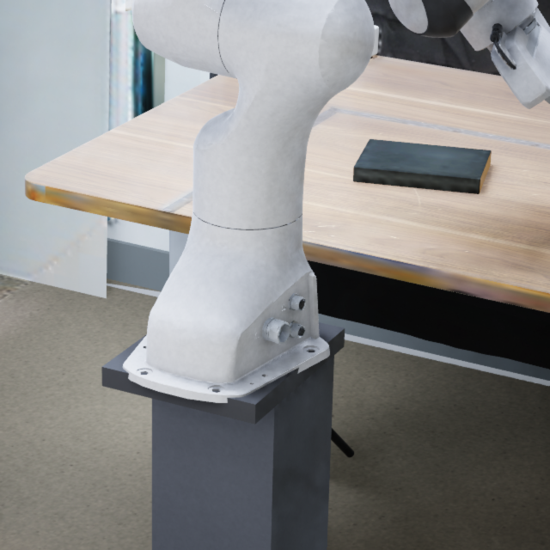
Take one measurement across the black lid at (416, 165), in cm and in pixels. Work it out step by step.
Real size ≈ 16.5 cm
Opposite edges: (357, 160), (487, 172)
Size in pixels = √((487 − 357)² + (172 − 160)²) = 131 px
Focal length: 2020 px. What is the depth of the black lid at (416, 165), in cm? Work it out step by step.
Distance from the camera = focal length × real size / size in pixels = 2020 × 16.5 / 131 = 254.4 cm
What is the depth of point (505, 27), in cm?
223.3
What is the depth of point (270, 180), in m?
1.953
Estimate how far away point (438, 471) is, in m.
3.669
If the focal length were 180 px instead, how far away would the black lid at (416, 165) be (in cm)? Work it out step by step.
Distance from the camera = focal length × real size / size in pixels = 180 × 16.5 / 131 = 22.7 cm
